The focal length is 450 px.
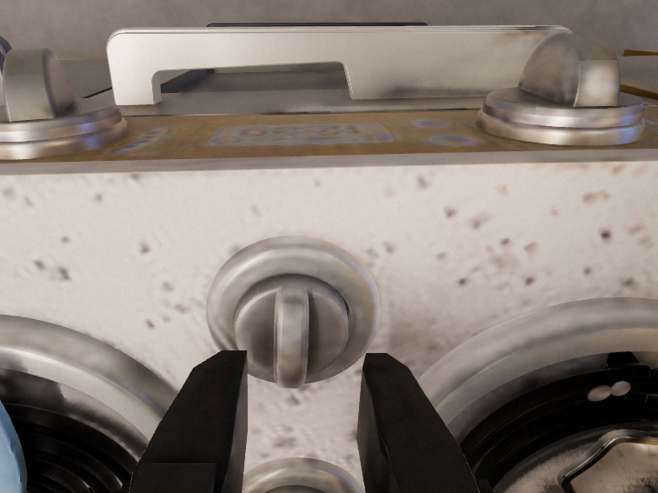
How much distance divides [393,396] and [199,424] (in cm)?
4.3

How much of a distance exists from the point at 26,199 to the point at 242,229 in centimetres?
6.1

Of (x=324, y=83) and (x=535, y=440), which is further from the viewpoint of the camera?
(x=324, y=83)

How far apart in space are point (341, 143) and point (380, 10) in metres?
0.579

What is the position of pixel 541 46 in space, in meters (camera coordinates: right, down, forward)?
(0.078, -0.074, 0.174)

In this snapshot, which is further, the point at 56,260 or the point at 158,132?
the point at 158,132

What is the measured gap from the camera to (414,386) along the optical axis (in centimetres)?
10.5

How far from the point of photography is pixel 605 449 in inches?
4.27

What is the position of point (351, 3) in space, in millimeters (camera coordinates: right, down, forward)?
(30, -344, 640)

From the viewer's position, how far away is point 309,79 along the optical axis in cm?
42.5

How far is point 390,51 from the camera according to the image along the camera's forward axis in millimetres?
234

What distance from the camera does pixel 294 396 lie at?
158 millimetres

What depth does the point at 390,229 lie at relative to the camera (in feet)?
0.430

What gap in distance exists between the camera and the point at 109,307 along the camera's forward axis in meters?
0.136

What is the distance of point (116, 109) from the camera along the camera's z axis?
16.4 centimetres

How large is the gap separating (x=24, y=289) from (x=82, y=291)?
0.058 ft

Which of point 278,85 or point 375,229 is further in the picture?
point 278,85
